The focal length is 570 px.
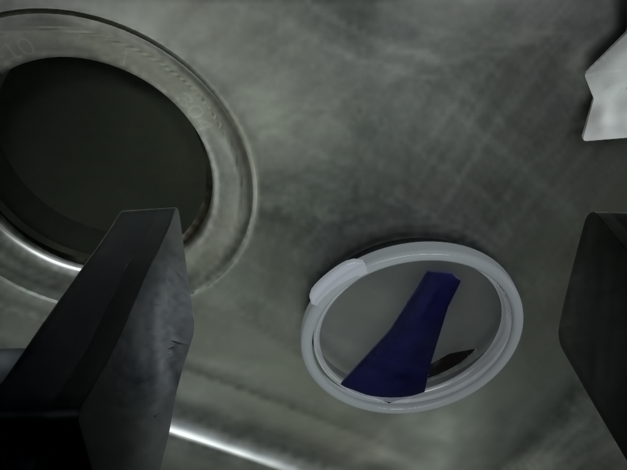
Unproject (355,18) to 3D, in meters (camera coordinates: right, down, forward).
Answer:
(0.013, -0.064, 0.171)

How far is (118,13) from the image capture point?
0.168 metres

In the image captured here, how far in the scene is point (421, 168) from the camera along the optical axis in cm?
20.2

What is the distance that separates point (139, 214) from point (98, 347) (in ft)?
0.087

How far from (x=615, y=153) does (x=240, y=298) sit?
0.149m

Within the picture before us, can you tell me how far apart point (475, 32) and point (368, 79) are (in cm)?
3.5

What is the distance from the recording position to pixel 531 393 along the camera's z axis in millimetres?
272

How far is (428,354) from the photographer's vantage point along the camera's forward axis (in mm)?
243

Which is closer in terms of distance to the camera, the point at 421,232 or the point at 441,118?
the point at 441,118

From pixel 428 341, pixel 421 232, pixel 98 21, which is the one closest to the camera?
pixel 98 21

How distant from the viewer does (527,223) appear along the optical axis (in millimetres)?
217

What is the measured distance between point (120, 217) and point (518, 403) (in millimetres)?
252

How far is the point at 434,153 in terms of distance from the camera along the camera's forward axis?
0.651ft

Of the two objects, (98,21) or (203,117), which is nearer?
(98,21)

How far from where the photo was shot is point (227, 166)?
20.2cm

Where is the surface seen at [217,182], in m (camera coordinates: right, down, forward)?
(-0.035, -0.019, 0.207)

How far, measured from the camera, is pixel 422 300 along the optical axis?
0.225 metres

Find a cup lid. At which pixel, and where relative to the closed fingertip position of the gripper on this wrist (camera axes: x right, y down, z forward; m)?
(391, 324), offset (0.023, 0.032, 0.148)
